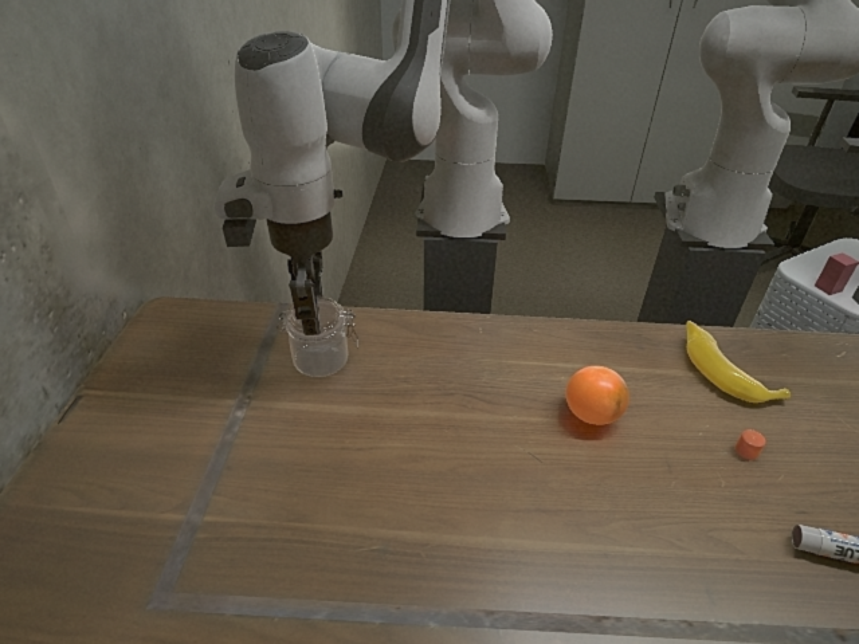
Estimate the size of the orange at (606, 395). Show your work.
Actual size ≈ 7.6 cm
Opposite edges: (566, 395), (629, 395)
Size in pixels = 629 - 566 = 63 px
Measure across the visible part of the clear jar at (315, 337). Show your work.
Actual size ≈ 9.4 cm
Opposite edges: (290, 349), (352, 320)
Size in pixels = sqrt((352 - 290)^2 + (349 - 320)^2) = 68 px
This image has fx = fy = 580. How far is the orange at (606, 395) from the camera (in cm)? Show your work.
Distance from the camera = focal length * actual size / size in pixels = 580 * 7.6 / 63 = 70.0 cm
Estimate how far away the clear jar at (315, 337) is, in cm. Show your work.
Distance from the camera = focal length * actual size / size in pixels = 580 * 9.4 / 68 = 80.2 cm
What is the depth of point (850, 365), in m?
0.84
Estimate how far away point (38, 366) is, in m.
0.71
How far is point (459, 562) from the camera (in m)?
0.60
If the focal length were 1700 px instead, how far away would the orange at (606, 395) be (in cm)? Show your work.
Distance from the camera = focal length * actual size / size in pixels = 1700 * 7.6 / 63 = 205.1 cm
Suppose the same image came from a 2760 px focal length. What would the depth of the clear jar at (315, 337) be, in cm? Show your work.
Distance from the camera = focal length * actual size / size in pixels = 2760 * 9.4 / 68 = 381.5 cm
